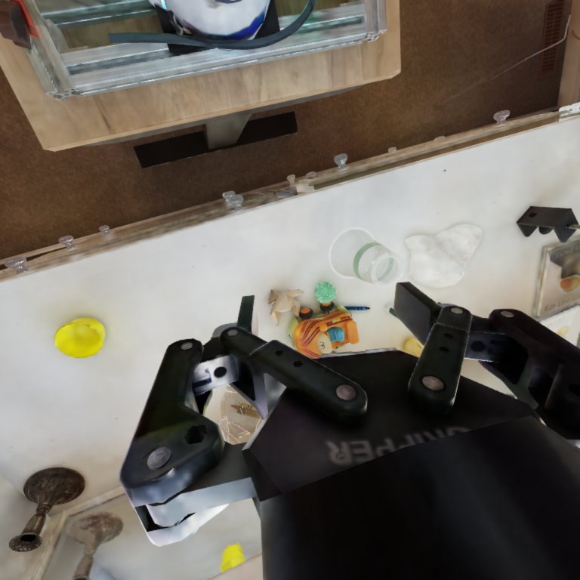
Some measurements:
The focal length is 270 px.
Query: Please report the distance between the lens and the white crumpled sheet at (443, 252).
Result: 490 millimeters
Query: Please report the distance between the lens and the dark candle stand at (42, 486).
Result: 476 millimeters
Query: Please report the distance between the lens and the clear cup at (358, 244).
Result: 429 millimeters
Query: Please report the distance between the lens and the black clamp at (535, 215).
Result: 539 millimeters
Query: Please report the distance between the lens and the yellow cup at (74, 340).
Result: 408 millimeters
